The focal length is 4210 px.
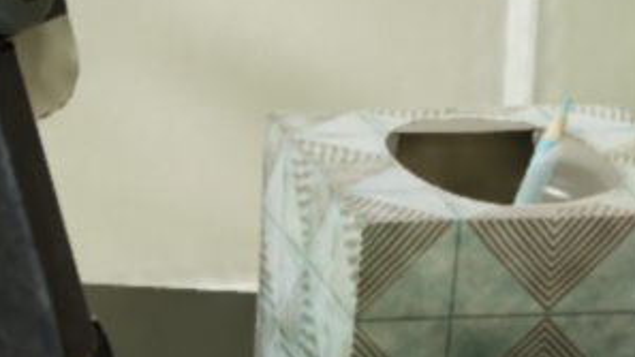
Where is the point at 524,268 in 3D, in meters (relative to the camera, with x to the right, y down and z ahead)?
(0.058, 0.025, 1.181)

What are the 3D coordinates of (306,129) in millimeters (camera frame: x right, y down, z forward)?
(-3, -15, 1246)

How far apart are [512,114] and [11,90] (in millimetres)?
814

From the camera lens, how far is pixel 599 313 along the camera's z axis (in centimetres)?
119.2

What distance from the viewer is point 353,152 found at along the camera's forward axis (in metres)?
1.224

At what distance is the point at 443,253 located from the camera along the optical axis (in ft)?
3.849

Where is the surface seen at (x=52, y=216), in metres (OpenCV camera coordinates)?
(-0.030, 0.004, 0.469)

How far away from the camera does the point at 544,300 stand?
3.891 feet

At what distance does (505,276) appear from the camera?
1.180m

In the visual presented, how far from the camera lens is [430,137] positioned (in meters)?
1.281

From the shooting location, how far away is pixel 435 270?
1.174 metres

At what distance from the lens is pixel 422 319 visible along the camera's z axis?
1.179 metres

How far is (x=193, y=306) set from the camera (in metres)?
1.483
